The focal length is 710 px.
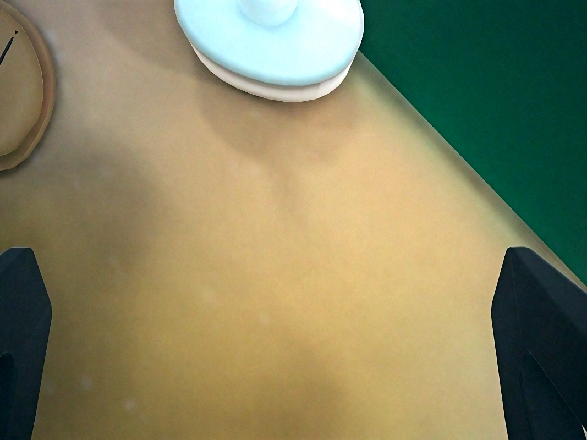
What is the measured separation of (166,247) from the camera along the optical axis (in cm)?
19.0

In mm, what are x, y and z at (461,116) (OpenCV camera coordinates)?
(48, -29, 200)

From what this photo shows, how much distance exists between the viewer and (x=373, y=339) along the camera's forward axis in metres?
0.191

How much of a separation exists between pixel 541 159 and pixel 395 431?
0.086 m

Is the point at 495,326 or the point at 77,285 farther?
the point at 77,285

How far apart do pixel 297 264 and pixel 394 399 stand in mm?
45

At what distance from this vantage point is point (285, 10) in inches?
5.56

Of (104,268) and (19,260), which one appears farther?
(104,268)

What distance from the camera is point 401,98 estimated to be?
190 mm

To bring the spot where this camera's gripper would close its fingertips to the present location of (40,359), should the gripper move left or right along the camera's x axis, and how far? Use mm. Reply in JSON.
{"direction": "left", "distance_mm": 34}

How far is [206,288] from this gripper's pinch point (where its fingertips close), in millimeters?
89

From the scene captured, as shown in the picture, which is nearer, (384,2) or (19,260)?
(19,260)

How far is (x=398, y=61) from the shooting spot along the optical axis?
0.200 metres

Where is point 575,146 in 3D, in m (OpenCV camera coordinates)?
(0.080, -0.021, 0.201)

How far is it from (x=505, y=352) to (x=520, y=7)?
5.16 inches

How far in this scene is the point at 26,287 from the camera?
0.322 ft

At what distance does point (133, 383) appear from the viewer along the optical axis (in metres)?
0.190

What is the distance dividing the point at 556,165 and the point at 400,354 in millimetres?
70

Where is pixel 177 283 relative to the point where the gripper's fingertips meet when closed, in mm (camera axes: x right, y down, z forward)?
(-28, 8, 86)

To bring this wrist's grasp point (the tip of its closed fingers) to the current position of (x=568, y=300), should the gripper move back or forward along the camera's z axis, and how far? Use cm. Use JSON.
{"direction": "back", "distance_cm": 2.1}

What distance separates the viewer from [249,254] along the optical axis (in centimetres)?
19.0

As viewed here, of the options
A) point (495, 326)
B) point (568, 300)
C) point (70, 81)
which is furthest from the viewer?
point (70, 81)

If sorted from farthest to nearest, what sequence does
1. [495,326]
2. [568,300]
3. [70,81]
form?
[70,81], [495,326], [568,300]

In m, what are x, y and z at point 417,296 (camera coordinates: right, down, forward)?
(0.034, 0.021, 0.191)

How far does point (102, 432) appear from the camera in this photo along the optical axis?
191mm

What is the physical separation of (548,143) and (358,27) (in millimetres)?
76
